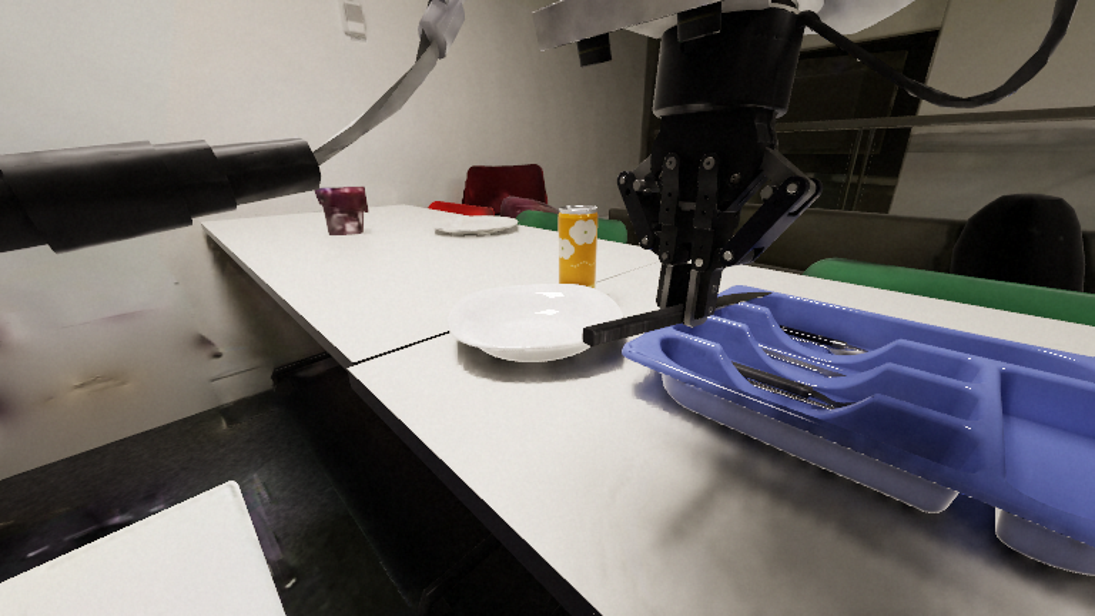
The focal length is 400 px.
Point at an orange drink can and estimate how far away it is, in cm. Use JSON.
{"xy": [571, 245], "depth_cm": 58.0}
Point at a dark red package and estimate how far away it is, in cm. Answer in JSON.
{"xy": [342, 213], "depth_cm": 117.7}
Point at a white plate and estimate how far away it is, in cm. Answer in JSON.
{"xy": [539, 317], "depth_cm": 57.2}
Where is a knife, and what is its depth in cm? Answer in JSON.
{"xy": [648, 320], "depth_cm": 24.8}
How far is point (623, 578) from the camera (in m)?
0.227
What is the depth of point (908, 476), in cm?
25.8
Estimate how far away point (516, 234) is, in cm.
118.0
